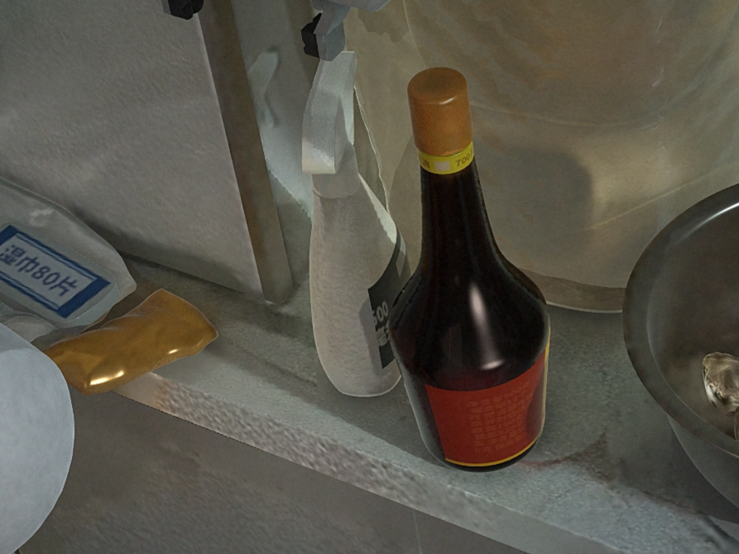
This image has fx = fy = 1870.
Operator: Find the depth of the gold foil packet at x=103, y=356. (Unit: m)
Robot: 1.199 m.
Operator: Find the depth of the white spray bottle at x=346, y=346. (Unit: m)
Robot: 1.175 m.
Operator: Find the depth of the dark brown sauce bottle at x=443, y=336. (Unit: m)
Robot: 1.072 m.
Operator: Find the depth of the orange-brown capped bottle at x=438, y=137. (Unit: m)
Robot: 0.997 m.
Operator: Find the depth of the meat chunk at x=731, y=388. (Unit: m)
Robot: 1.141 m.
